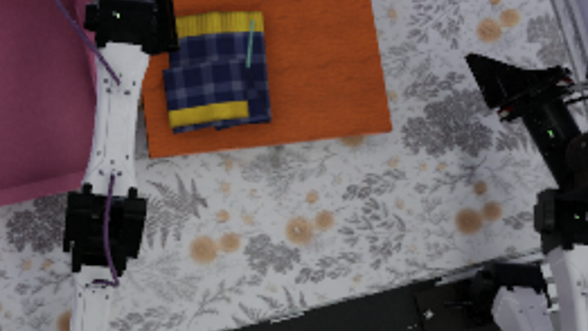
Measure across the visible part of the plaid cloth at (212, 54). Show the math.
Actual span ≈ 17.5 cm
Edge pixels: (209, 11), (220, 130)
Span in pixels = √((220 − 209)² + (130 − 11)²) = 120 px
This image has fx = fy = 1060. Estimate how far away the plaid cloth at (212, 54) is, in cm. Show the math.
Depth = focal length × actual span / span in pixels = 1060 × 17.5 / 120 = 154.6 cm
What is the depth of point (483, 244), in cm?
160.4
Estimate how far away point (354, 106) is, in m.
1.553
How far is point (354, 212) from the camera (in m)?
1.591
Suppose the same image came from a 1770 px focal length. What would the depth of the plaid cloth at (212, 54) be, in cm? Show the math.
Depth = focal length × actual span / span in pixels = 1770 × 17.5 / 120 = 258.1 cm
